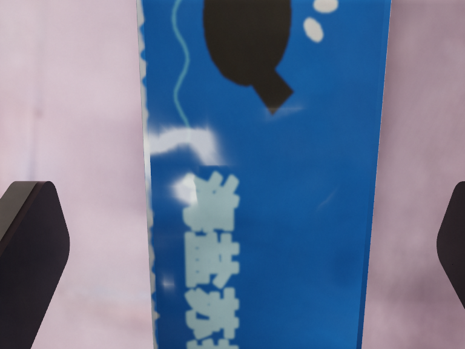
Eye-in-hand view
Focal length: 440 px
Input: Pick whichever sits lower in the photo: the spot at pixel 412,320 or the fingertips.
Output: the spot at pixel 412,320
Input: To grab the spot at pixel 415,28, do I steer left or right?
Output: right
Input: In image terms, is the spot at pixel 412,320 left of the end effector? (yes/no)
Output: no
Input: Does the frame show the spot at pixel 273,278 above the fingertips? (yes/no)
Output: no
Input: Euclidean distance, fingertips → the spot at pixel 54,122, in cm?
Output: roughly 7 cm
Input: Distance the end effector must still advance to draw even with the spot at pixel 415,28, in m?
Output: roughly 0.05 m
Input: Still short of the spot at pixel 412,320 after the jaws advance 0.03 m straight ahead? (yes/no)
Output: no
